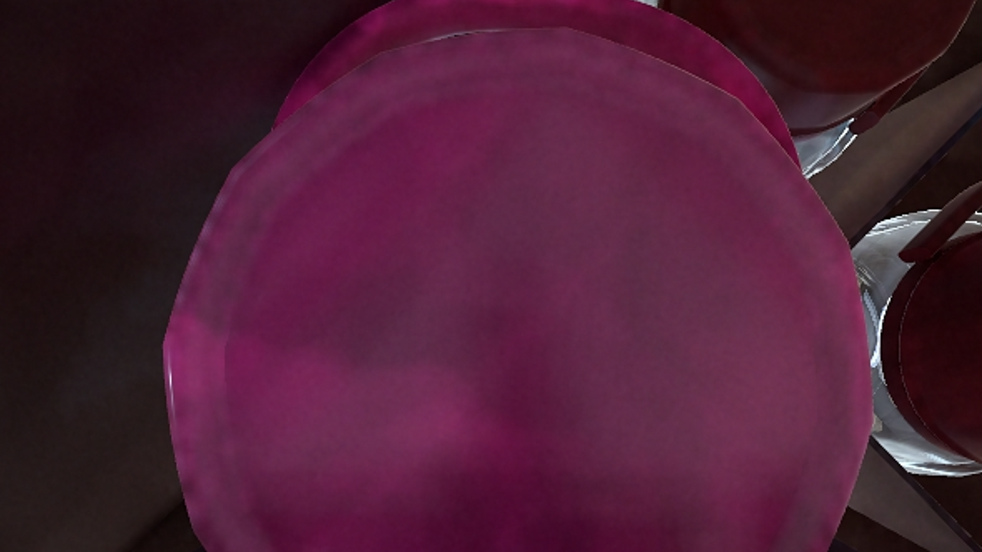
**Question:** Is the surface at [834, 207] less than 410mm away from the gripper tips or not? (Y/N)
**Answer:** Y.

**Question:** Measure the sideways offset of the surface at [942, 107] from the jaws. Measure in millimetres. Answer in a sentence.
**Answer:** Seen from the wrist camera, the surface at [942, 107] is offset from the fingertips by 169mm right.

**Question:** wrist view, fingers at the surface at [942, 107], up or down? Answer in a sentence.
**Answer:** Per the wrist feed, pointing the jaws at the surface at [942, 107] needs a move up.

**Question:** gripper to the surface at [29, 492]: go left or go right? Answer in a sentence.
**Answer:** Relative to my fingers, the surface at [29, 492] is on my left.

**Question:** How far forward of the tool tip is the surface at [942, 107], along the tool axis in millimetres? Answer in a sentence.
**Answer:** In the gripper's forward direction, the gap from the tips to the surface at [942, 107] measures 139mm.

**Question:** For this image, determine the depth of the surface at [29, 492]. Measure in millimetres. Answer in a sentence.
**Answer:** The camera sees the surface at [29, 492] at a depth of 177mm.

